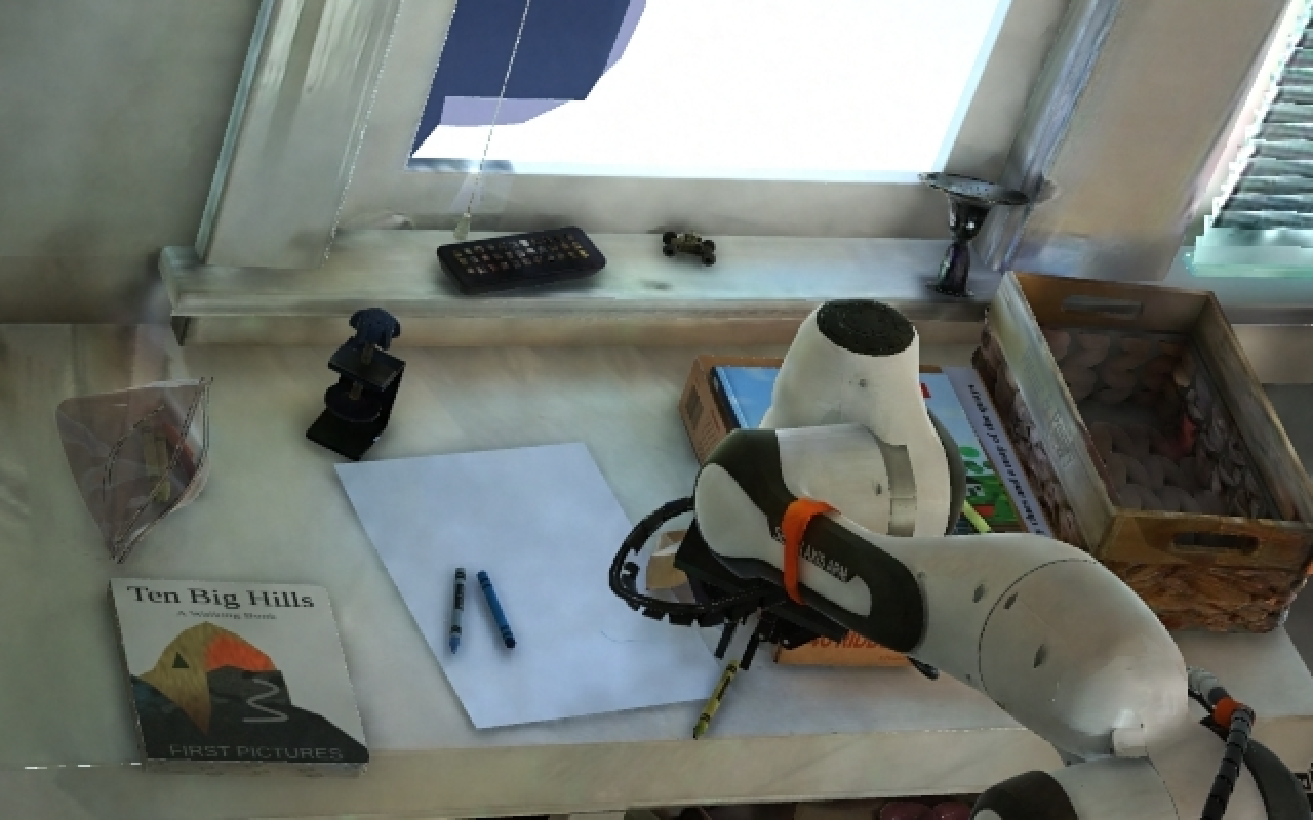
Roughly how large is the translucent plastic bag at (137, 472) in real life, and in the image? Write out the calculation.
Real size ~ 10.0 cm
Edges: (76, 483), (210, 459)
Apparent size = sqrt((210 - 76)**2 + (483 - 459)**2) = 136 px
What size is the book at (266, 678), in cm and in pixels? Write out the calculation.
Real size ~ 16.4 cm
Edges: (123, 676), (350, 680)
Apparent size = sqrt((350 - 123)**2 + (680 - 676)**2) = 227 px
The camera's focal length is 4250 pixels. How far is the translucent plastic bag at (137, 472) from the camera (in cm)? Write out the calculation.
Depth = focal length * real size / apparent size = 4250 * 10.0 / 136 = 312.5 cm
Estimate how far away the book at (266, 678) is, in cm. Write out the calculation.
Depth = focal length * real size / apparent size = 4250 * 16.4 / 227 = 307.0 cm
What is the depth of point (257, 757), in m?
2.933
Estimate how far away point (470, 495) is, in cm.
322.9
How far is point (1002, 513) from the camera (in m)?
3.290
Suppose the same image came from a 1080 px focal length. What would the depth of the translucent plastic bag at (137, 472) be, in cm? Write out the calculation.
Depth = focal length * real size / apparent size = 1080 * 10.0 / 136 = 79.4 cm
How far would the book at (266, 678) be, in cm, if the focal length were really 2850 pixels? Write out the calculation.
Depth = focal length * real size / apparent size = 2850 * 16.4 / 227 = 205.9 cm
